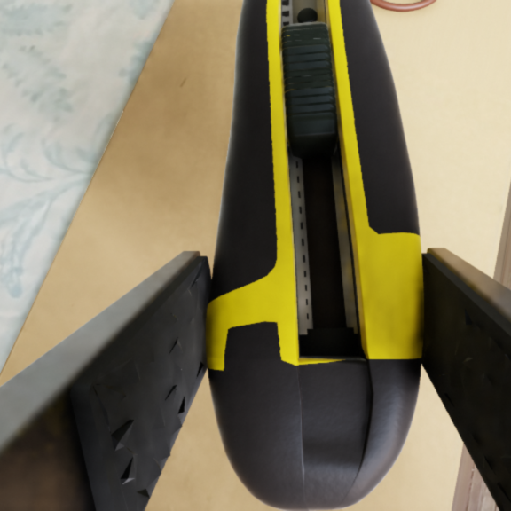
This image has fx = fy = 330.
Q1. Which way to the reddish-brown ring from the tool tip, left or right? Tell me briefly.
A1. Right.

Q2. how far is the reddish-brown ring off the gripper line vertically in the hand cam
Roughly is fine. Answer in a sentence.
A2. Nudge it 0.11 meters up.

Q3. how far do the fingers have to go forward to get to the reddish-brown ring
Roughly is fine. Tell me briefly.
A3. Estimated 0.14 meters.

